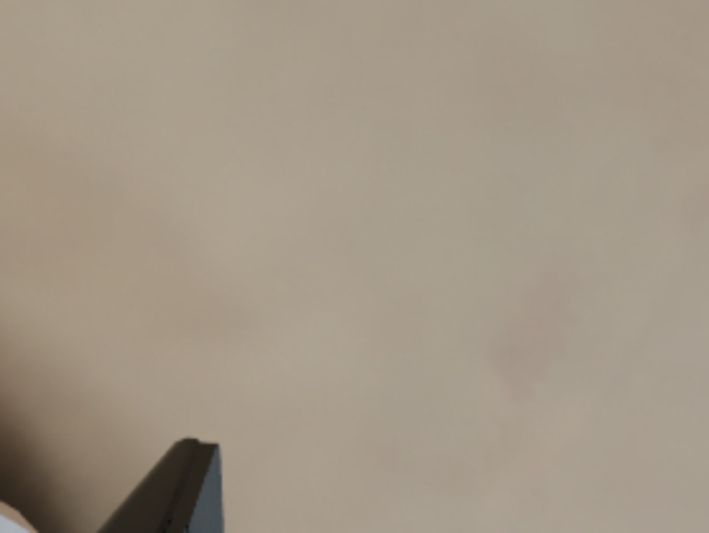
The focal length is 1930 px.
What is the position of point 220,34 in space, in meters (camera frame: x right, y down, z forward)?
(-0.019, -0.032, 0.274)

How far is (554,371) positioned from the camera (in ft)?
0.954

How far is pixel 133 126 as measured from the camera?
0.921 ft

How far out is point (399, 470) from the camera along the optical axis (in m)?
0.301

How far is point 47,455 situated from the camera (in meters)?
0.306

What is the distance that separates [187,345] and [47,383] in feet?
0.076

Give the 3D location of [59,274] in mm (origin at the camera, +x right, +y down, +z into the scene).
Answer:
(-44, 1, 292)

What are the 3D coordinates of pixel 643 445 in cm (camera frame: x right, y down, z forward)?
(4.5, 2.8, 29.5)

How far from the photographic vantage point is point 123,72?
0.910 ft

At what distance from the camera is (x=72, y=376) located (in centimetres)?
29.9

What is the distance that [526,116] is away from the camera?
0.274m

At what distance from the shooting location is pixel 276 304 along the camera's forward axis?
0.291 m

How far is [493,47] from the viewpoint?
0.887ft
